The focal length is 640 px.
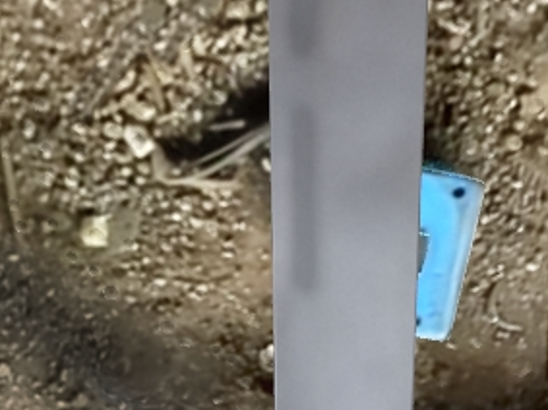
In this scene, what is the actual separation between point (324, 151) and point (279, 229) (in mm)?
15

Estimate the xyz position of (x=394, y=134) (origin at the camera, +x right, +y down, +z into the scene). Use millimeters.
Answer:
(20, -11, 102)

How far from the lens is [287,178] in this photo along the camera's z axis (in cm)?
10.4

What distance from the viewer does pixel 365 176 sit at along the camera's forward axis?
10.3 centimetres

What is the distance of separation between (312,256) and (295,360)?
19mm

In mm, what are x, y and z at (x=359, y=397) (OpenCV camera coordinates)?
(15, 34, 108)

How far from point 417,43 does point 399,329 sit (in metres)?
0.047

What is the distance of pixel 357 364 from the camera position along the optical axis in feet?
0.353

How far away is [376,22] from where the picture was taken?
0.099 metres

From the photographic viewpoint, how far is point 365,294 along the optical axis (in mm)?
106

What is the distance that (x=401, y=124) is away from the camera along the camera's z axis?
101mm

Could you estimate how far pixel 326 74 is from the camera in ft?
0.331

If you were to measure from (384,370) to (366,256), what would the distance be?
2.1 centimetres

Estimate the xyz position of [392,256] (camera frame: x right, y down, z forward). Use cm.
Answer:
(2.0, 0.9, 10.4)

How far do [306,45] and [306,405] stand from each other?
6.0 cm

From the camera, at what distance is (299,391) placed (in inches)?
4.29

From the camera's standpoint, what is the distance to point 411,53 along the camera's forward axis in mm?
100
